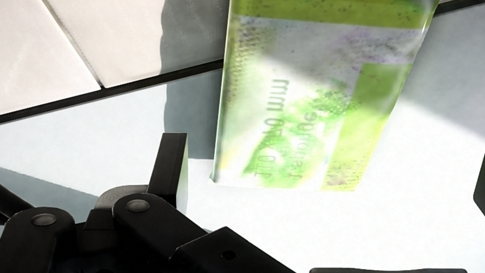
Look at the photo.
To bring the tool in line with the surface at x=472, y=225, nudge it right.
With respect to the fingers, the surface at x=455, y=126 is located on the right.
I can touch the surface at x=233, y=218 with my fingertips by moving 2.6cm left, 9.9cm down and 10.9cm forward.
The z-distance from the camera to the surface at x=472, y=225 is 32.6cm.
